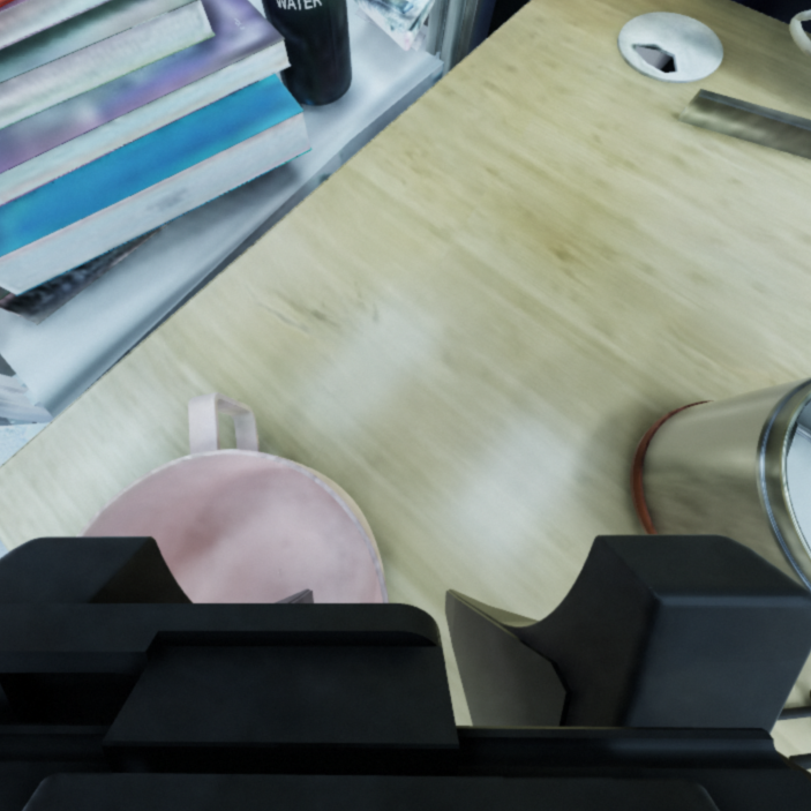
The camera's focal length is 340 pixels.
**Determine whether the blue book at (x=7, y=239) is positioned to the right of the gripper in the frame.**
no

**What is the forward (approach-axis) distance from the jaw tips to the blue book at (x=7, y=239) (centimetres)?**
15.4

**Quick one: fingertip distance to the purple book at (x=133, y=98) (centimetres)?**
37.7

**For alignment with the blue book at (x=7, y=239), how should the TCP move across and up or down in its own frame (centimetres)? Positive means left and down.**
[27.4, -15.5]

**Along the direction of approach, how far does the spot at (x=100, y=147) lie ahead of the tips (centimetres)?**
19.1

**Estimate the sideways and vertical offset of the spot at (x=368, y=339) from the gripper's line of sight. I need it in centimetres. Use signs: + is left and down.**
[0.8, -8.6]

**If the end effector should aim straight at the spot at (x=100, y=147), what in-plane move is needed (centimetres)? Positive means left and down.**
[21.7, -22.5]

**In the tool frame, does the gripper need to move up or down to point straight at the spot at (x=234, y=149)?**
up

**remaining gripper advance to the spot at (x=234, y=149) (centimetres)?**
20.3

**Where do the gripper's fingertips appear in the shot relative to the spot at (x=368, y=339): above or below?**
below

